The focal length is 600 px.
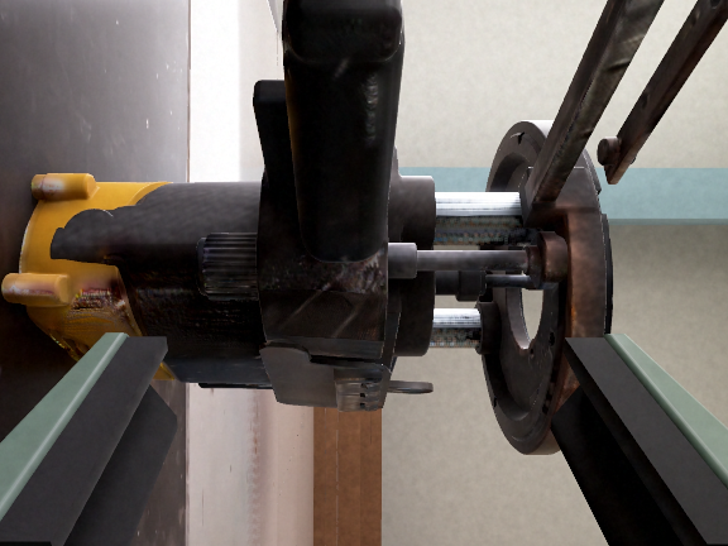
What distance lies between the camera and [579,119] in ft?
0.61

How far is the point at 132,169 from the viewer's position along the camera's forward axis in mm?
384

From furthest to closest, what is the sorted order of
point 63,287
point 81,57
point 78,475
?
1. point 81,57
2. point 63,287
3. point 78,475

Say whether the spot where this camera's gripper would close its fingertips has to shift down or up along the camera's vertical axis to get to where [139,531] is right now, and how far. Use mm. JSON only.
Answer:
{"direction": "down", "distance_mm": 157}

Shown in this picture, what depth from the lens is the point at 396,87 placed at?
0.492 ft

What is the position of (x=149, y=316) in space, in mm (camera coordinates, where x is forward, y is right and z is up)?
(250, -90, -18)

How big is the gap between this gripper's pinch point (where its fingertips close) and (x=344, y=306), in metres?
0.09

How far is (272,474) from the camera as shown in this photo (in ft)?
4.38

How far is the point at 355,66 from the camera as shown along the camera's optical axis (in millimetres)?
138

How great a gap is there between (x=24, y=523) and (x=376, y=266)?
15.4 cm

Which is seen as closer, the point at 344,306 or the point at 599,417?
the point at 599,417

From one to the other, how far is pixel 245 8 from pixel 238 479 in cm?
75.6

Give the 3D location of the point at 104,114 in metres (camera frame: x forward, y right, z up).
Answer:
(0.340, -0.148, 0.091)

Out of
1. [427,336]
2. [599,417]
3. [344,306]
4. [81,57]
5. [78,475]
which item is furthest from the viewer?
[81,57]

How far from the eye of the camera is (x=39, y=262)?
0.25 metres

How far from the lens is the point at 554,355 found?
23.2 centimetres

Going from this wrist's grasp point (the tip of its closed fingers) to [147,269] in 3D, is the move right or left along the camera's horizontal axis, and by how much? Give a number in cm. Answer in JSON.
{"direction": "left", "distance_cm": 8.9}

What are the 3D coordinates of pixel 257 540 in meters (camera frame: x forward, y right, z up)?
(1.107, -0.198, -0.494)

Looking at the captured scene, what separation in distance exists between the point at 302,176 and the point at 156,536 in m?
0.37

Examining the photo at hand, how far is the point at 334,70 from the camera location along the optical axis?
0.14 m

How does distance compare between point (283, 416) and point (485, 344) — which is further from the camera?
point (283, 416)

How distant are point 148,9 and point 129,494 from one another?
40.2 centimetres

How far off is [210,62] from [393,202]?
581mm

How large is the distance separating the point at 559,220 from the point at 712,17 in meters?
0.09

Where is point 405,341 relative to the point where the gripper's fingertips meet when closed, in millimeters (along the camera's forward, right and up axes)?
(141, 19, -15)

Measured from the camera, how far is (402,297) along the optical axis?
263 millimetres

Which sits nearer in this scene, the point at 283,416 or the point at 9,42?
the point at 9,42
